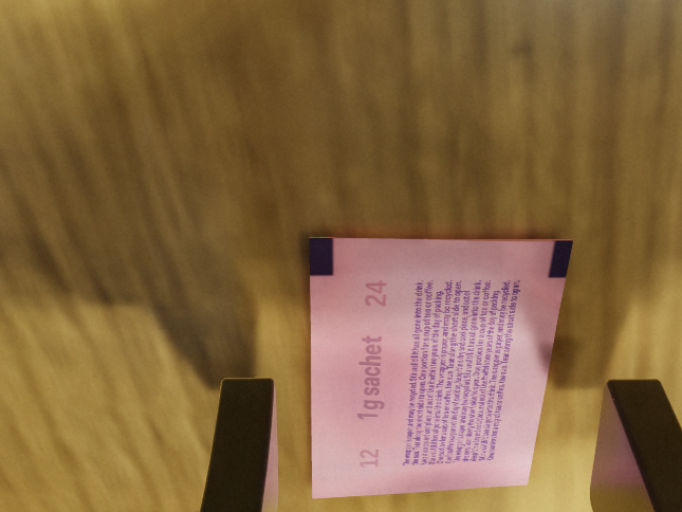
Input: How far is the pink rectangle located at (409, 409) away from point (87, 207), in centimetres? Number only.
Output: 5.7
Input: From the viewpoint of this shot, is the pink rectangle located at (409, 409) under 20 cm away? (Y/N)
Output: Y
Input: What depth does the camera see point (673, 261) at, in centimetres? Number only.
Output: 15.5
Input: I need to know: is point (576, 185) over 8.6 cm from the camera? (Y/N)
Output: Y
